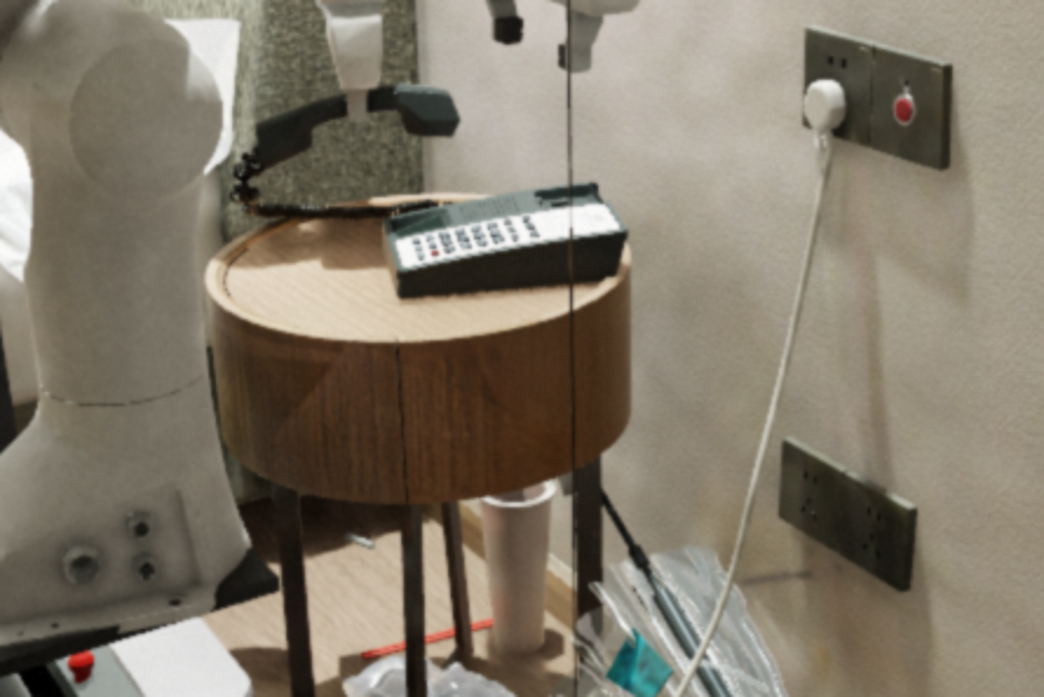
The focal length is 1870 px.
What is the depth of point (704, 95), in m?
1.721
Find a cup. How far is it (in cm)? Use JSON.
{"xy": [512, 562], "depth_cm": 208.1}
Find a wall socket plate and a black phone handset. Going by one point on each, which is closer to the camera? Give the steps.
Wall socket plate: at (876, 83), depth ≈ 150.0 cm
Black phone handset: at (287, 127), depth ≈ 178.8 cm
Compare the depths: 150.0 < 178.8
Closer: wall socket plate
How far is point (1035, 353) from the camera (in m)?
1.430
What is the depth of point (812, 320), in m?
1.661
